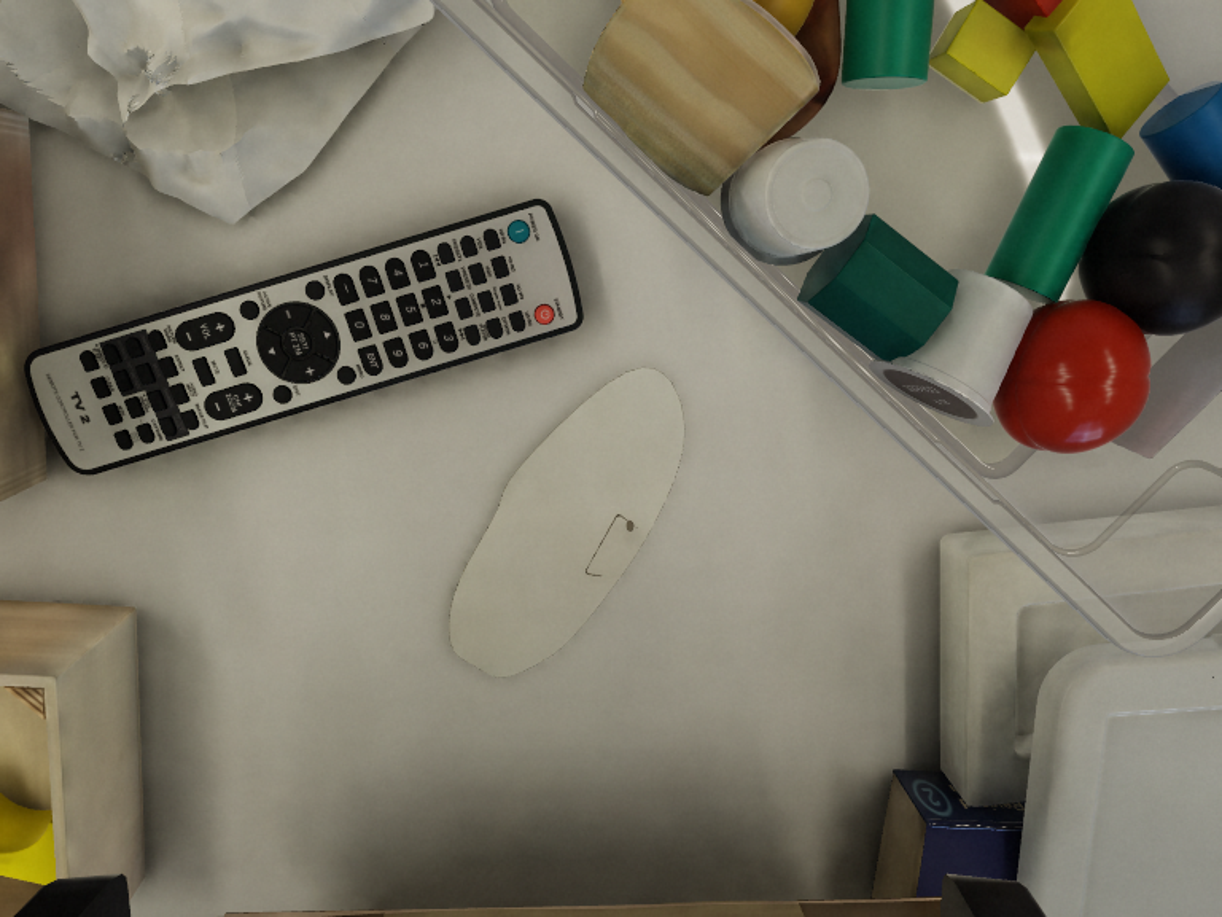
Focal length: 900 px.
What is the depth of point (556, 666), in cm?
39.6
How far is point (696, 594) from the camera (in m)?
0.392
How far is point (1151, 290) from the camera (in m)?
0.320
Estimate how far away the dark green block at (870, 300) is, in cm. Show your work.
Actual span ≈ 4.0 cm
Edges: (844, 335), (914, 245)
Span in pixels = sqrt((914 - 844)^2 + (335 - 245)^2) = 114 px
Distance = focal length * actual span / span in pixels = 900 * 4.0 / 114 = 31.6 cm
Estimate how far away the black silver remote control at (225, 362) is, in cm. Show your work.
Actual span ≈ 20.6 cm
Edges: (39, 419), (570, 259)
Span in pixels = sqrt((570 - 39)^2 + (419 - 259)^2) = 555 px
Distance = focal length * actual span / span in pixels = 900 * 20.6 / 555 = 33.4 cm
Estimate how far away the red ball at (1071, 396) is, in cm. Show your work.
Actual span ≈ 5.7 cm
Edges: (1048, 450), (1112, 305)
Span in pixels = sqrt((1112 - 1048)^2 + (450 - 305)^2) = 158 px
Distance = focal length * actual span / span in pixels = 900 * 5.7 / 158 = 32.5 cm
